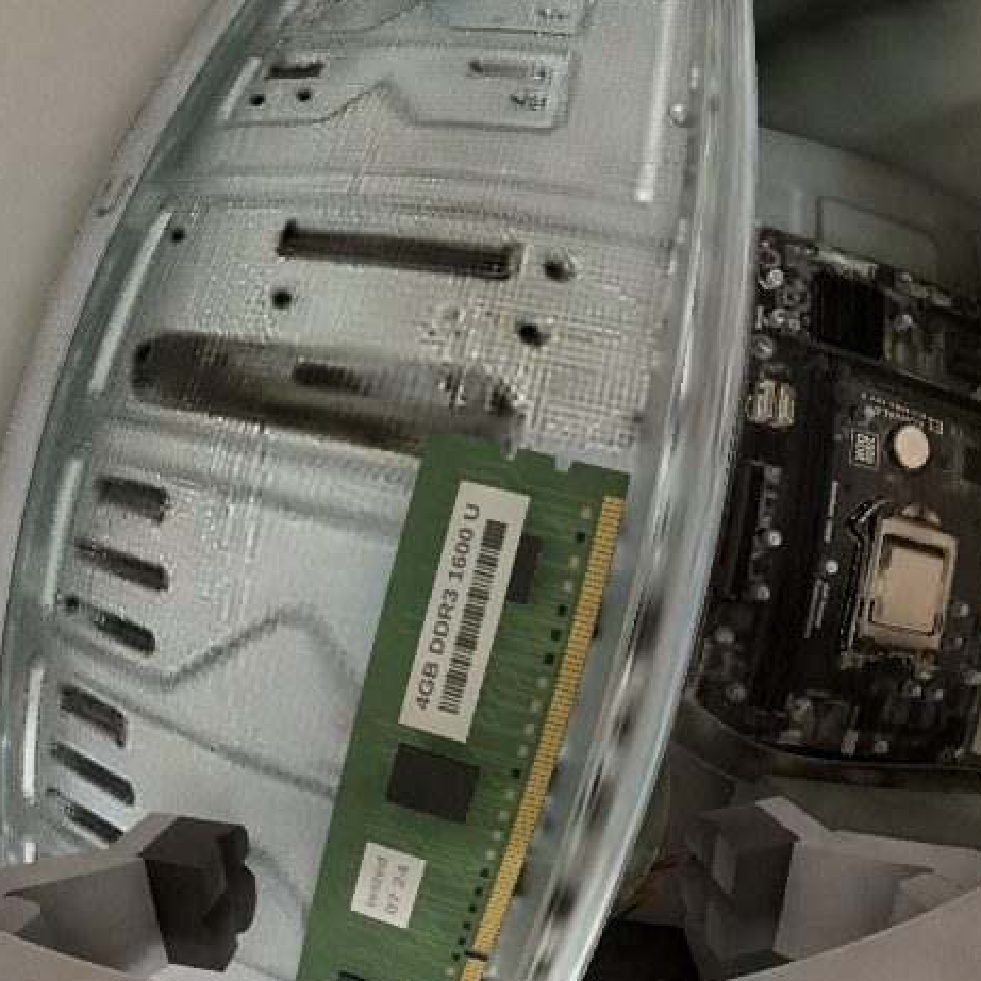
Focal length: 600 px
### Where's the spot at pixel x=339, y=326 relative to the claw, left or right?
Left.

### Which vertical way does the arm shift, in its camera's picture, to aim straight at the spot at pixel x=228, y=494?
Up.

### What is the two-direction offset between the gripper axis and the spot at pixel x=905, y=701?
Right: 0.189m, down: 0.022m.

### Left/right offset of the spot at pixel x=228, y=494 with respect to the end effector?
Left: 0.040m.

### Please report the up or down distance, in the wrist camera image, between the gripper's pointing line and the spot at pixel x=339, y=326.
Up: 0.085m.

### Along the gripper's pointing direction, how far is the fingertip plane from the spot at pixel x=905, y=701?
Roughly 0.121m.

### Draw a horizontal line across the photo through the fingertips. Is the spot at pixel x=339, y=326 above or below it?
Above.

